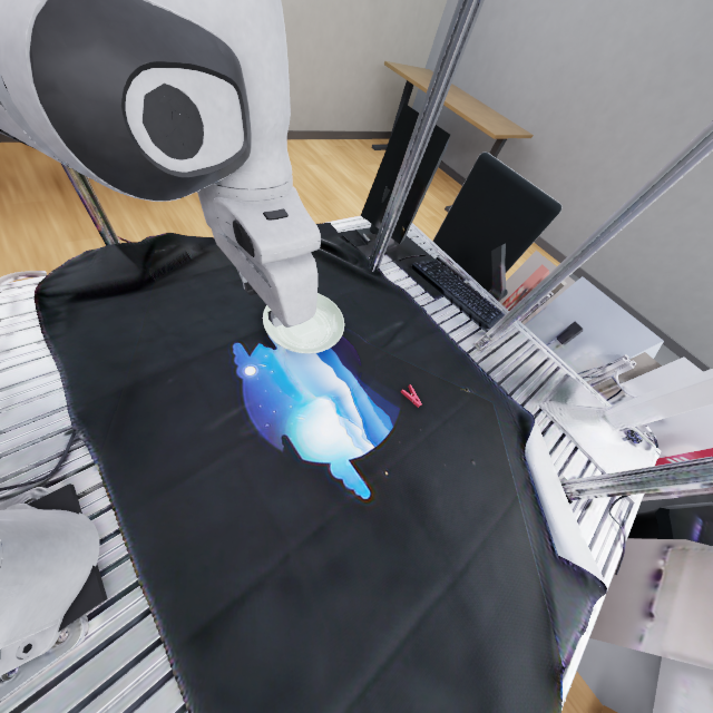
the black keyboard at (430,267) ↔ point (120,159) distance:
91.8 cm.
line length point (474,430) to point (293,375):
45.2 cm.
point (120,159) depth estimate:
14.3 cm.
